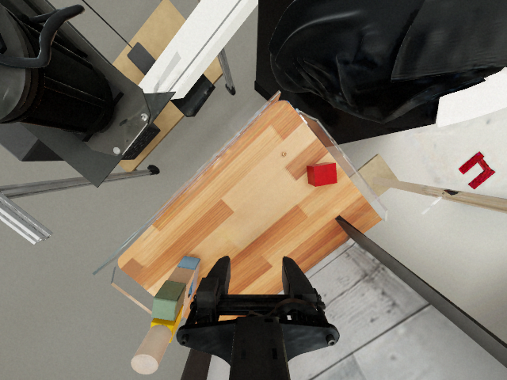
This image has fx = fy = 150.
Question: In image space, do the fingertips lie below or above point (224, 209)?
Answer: below

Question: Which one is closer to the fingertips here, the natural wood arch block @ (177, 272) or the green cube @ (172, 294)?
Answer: green cube

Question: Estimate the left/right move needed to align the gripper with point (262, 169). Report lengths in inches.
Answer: right 0.5

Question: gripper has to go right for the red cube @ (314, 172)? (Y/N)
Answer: Y

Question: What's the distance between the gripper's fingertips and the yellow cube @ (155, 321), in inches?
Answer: 6.1

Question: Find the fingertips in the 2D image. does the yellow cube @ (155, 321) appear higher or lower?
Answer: lower

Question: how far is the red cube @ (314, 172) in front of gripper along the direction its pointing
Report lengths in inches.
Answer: 2.8

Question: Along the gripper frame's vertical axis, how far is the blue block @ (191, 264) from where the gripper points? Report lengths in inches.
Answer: down 2.4

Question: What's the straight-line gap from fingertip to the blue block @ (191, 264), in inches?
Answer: 5.8

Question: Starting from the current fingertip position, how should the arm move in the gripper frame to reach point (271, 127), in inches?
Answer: right 0.9 / up 6.1 / forward 3.9

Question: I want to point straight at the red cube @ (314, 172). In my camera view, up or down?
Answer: up

